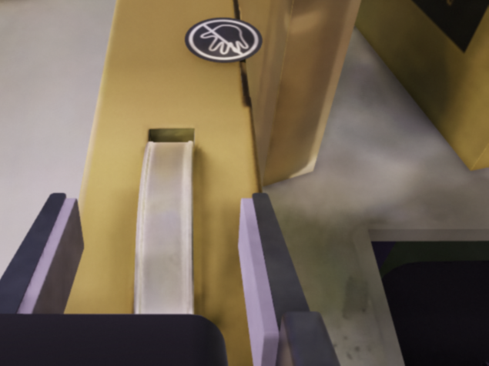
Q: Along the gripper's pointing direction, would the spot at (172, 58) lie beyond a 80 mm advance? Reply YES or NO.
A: YES.
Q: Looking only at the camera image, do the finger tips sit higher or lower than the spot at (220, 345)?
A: Higher.
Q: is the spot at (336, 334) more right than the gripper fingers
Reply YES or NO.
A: YES.
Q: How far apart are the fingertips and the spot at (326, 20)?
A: 346 mm.
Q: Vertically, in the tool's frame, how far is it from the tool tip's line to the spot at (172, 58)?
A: 10 mm up.
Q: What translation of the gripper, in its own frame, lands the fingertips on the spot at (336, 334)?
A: 148 mm right; 285 mm down; 211 mm forward.
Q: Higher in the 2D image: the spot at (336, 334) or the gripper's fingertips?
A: The gripper's fingertips.
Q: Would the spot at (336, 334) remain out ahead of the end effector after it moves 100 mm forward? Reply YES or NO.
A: YES.
